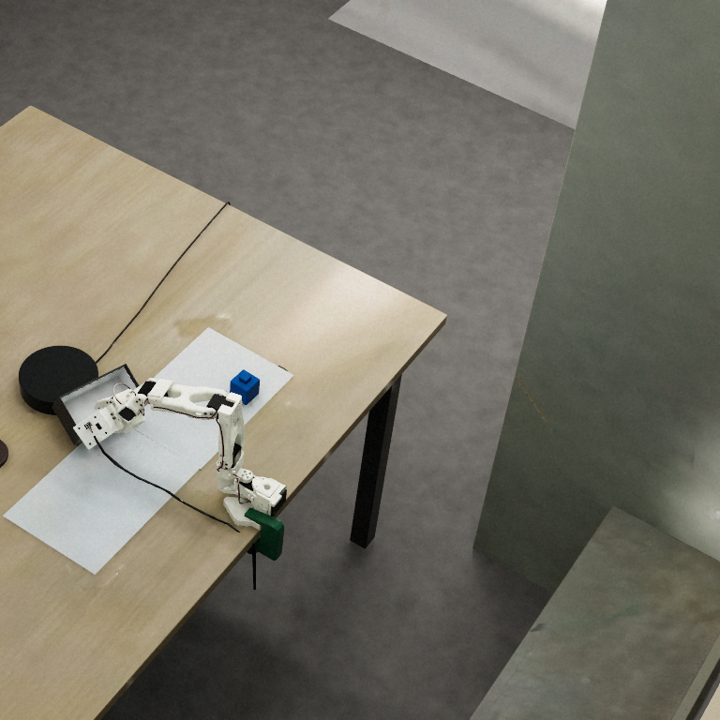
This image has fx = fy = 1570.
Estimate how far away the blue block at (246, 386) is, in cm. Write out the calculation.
Real span ≈ 5.9 cm
Edges: (234, 376), (256, 396)
Span in pixels = √((256 − 234)² + (396 − 376)²) = 30 px
Distance from the camera = focal length × real span / span in pixels = 1570 × 5.9 / 30 = 308.8 cm
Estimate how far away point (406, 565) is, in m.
3.722
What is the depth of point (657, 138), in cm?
276.0
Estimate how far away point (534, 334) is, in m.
3.218
